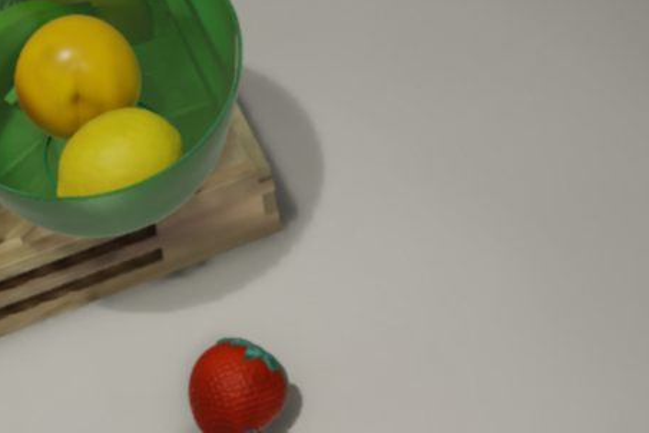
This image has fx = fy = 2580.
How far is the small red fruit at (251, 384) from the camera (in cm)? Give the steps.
Real size ≈ 4.7 cm
Edge pixels: (189, 384), (289, 384)
Size in the image = 289 − 189 = 100 px
Depth = focal length × real size / size in the image = 2580 × 4.7 / 100 = 121.3 cm
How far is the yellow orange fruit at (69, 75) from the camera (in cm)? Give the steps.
Real size ≈ 6.1 cm
Edge pixels: (17, 101), (130, 45)
Size in the image = √((130 − 17)² + (101 − 45)²) = 126 px
Depth = focal length × real size / size in the image = 2580 × 6.1 / 126 = 124.9 cm
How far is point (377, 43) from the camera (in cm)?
138.4
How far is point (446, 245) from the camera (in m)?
1.291
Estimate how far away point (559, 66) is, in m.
1.357
